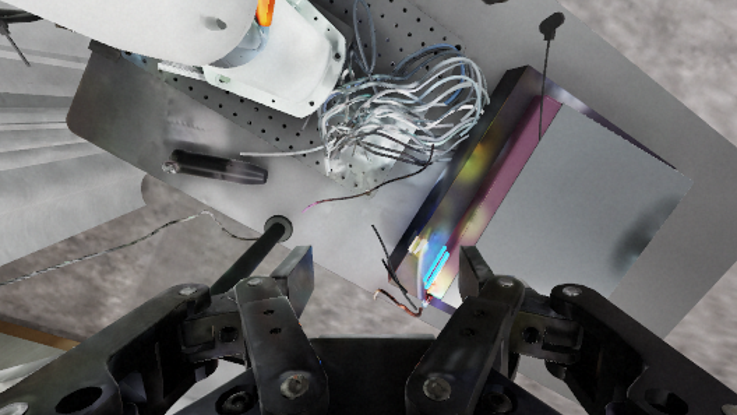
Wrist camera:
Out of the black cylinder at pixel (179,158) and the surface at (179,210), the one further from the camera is the surface at (179,210).
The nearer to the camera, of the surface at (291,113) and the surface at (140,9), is the surface at (140,9).
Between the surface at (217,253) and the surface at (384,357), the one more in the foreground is the surface at (384,357).
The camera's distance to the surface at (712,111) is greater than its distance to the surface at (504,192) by 863 millimetres.
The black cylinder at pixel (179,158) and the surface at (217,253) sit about 1041 millimetres from each other.
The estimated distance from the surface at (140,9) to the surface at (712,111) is 1965 millimetres.
